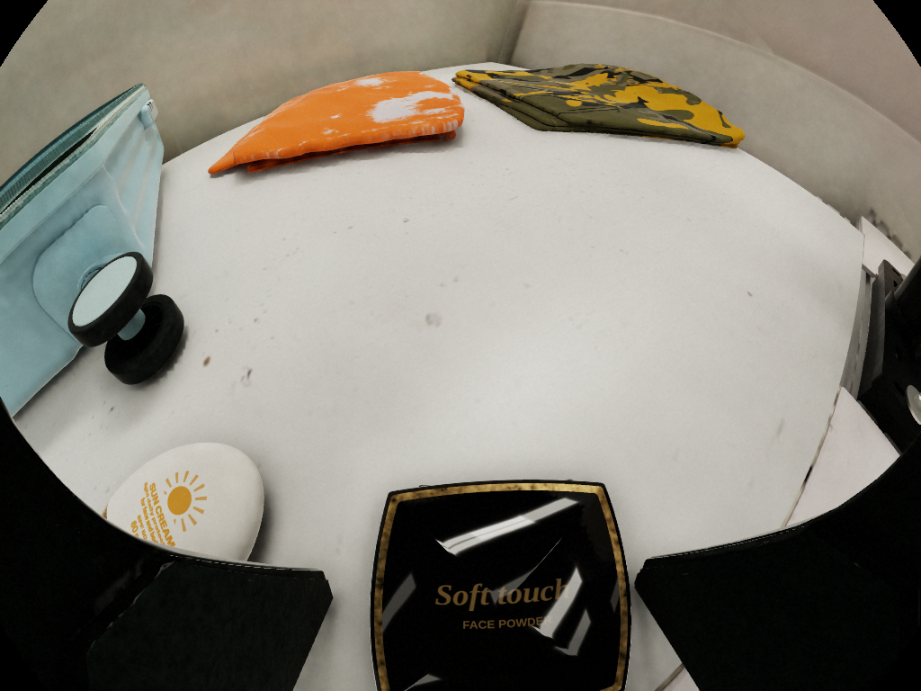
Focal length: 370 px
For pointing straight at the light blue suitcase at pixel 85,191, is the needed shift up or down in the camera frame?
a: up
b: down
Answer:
a: up
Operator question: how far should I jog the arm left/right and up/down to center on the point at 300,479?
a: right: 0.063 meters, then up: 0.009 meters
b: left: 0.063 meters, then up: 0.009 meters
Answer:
b: left: 0.063 meters, then up: 0.009 meters
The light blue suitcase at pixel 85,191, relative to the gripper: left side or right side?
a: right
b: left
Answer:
b: left
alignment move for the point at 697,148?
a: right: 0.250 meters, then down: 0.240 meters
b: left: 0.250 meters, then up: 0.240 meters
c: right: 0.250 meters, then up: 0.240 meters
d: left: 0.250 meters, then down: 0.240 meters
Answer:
c: right: 0.250 meters, then up: 0.240 meters
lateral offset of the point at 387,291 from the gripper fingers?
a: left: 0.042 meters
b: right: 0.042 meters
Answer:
a: left: 0.042 meters
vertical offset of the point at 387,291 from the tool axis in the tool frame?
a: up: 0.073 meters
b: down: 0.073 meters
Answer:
a: up: 0.073 meters
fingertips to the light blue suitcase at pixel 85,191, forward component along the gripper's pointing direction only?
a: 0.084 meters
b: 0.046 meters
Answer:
b: 0.046 meters
